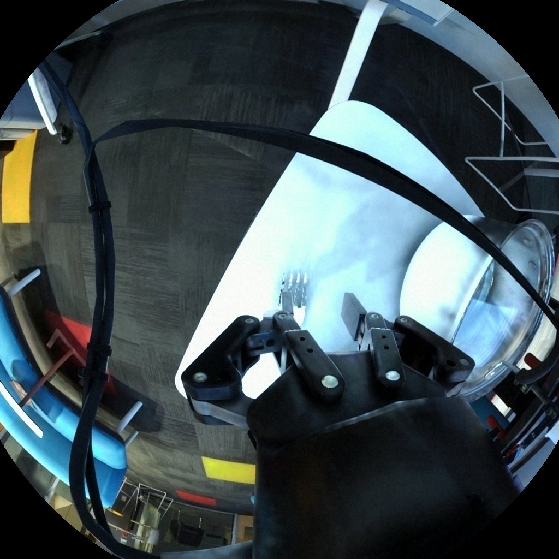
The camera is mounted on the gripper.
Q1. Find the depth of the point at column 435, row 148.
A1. 0.669 m

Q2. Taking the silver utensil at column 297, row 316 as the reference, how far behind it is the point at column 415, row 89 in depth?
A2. 0.371 m

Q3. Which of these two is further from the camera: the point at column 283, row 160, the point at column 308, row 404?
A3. the point at column 283, row 160

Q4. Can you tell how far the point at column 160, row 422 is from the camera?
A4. 1.222 m

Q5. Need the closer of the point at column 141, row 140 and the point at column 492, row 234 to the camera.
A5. the point at column 492, row 234

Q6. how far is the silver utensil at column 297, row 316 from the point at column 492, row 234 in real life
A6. 0.182 m

